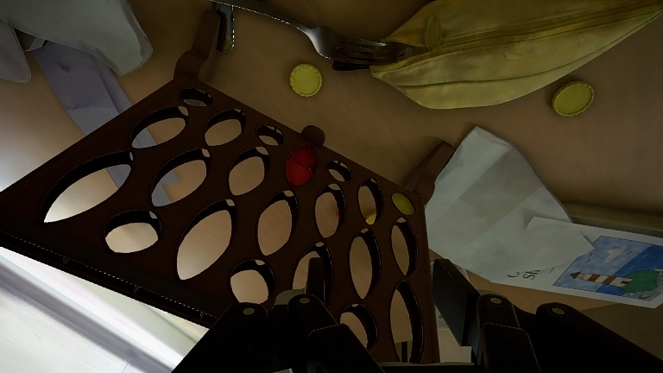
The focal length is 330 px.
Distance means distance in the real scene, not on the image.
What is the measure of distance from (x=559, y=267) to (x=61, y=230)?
1.575 ft

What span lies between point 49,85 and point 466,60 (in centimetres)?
45.7

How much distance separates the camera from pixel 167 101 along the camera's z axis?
26.2 cm

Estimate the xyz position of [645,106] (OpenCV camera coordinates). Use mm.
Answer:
(287, -73, 304)

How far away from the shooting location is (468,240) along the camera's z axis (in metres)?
0.407

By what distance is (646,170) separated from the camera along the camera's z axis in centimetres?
34.0

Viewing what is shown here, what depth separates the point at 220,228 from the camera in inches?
19.49

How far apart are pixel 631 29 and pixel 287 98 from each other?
0.284 m

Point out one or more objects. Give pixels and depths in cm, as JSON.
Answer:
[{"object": "brown game rack", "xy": [106, 144], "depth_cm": 20.8}, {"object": "white tissue", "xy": [480, 199], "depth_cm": 38.0}, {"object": "yellow disc", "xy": [576, 95], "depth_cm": 30.2}, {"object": "fork", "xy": [326, 39], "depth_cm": 28.2}]

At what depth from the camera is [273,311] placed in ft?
0.388

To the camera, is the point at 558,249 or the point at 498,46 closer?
the point at 498,46

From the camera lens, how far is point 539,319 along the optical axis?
0.112 metres

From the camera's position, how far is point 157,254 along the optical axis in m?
0.175

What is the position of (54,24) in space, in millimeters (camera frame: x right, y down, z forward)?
(-255, -149, 305)

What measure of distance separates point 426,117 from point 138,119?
0.259 metres

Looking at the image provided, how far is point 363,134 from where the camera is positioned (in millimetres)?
365

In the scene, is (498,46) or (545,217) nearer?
(498,46)

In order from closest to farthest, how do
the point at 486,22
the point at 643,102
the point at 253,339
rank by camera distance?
the point at 253,339, the point at 486,22, the point at 643,102
